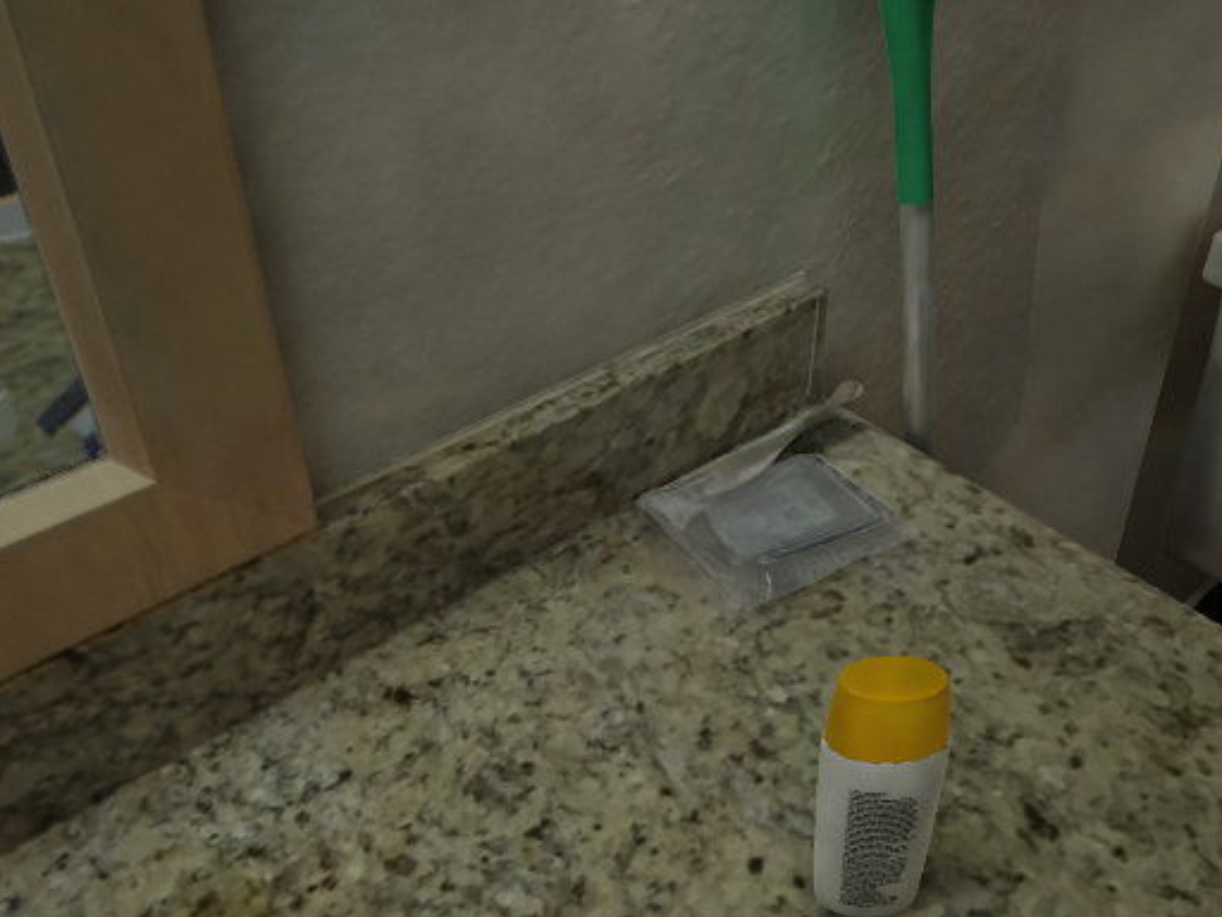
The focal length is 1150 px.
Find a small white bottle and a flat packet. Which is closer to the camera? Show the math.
Small white bottle: at (886, 858), depth ≈ 39.9 cm
Flat packet: at (803, 543), depth ≈ 57.7 cm
Comparison: 39.9 < 57.7
Answer: small white bottle
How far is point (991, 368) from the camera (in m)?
0.877
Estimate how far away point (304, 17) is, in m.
0.412
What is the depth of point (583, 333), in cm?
57.1
